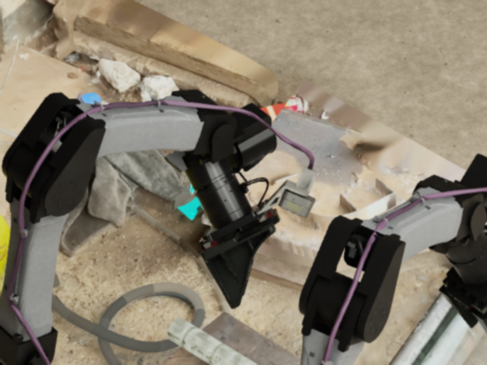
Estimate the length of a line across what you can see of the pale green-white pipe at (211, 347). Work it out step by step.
Real size ≈ 3.2 cm
Opposite edges: (204, 360), (216, 339)
Apparent size = √((216 - 204)² + (360 - 339)²) = 24 px
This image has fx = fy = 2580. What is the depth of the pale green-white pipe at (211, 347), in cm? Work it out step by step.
Depth = focal length · real size / apparent size = 2580 · 3.2 / 24 = 344.0 cm
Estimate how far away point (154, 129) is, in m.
3.217
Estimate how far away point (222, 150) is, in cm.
330.8
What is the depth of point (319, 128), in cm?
376.4
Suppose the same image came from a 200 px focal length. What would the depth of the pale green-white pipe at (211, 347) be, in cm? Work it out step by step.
Depth = focal length · real size / apparent size = 200 · 3.2 / 24 = 26.7 cm
